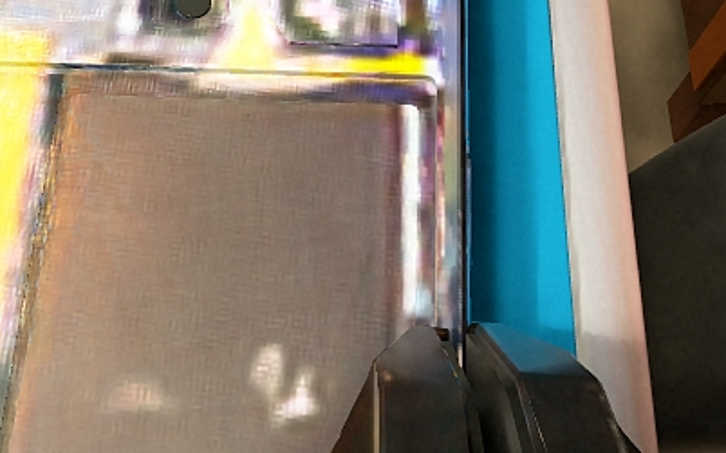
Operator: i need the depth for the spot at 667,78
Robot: Approx. 94.2 cm.
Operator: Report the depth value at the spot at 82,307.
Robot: Approx. 11.1 cm.
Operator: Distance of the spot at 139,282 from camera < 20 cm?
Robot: Yes.
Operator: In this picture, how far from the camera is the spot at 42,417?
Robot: Approx. 10.7 cm.
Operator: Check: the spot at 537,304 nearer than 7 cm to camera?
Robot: No.
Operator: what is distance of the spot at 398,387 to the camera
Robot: Approx. 7.6 cm.
